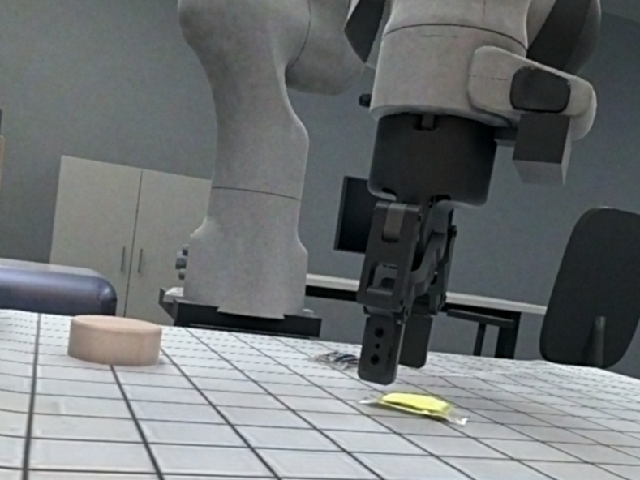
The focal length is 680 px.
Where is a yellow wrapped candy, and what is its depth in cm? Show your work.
Pixel: (456, 415)
Opposite edges: (370, 395), (469, 416)
Span in pixels = sqrt((469 - 370)**2 + (416 - 395)**2) = 101 px
Real span ~ 6.6 cm
Distance = focal length * real span / span in pixels = 680 * 6.6 / 101 = 44.4 cm
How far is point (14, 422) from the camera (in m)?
0.295
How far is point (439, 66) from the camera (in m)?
0.388
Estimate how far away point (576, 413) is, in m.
0.511
